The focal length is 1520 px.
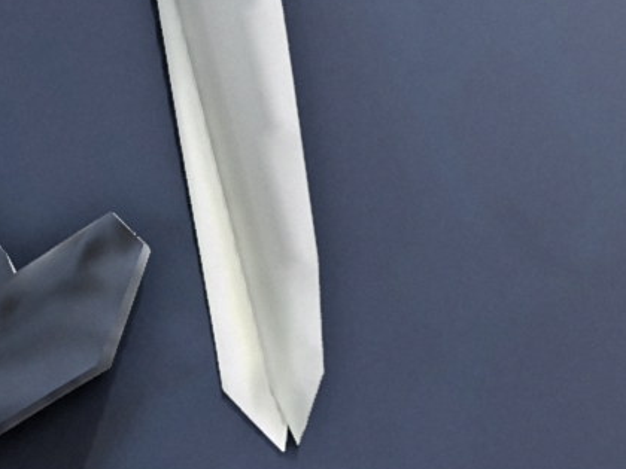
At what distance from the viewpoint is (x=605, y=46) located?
25.5 cm

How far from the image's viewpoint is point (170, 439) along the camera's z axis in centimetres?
25.4

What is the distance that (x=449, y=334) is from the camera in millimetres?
251

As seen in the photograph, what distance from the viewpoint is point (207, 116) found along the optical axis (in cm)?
25.7

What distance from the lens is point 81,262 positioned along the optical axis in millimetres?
245

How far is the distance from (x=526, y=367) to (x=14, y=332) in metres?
0.082

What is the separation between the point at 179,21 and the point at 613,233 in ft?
0.268

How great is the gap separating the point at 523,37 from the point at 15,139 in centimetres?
8.8

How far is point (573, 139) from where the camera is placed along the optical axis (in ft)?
0.832

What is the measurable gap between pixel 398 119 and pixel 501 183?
0.021 m

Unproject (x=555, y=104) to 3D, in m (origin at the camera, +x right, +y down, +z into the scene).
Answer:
(0.041, -0.022, 0.255)

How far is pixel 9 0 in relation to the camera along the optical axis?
270mm

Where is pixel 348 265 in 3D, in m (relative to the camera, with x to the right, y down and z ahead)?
(0.006, 0.005, 0.255)

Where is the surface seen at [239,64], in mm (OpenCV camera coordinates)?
(-12, -29, 257)

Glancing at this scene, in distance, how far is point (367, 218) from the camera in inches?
10.06

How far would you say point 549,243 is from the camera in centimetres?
25.1
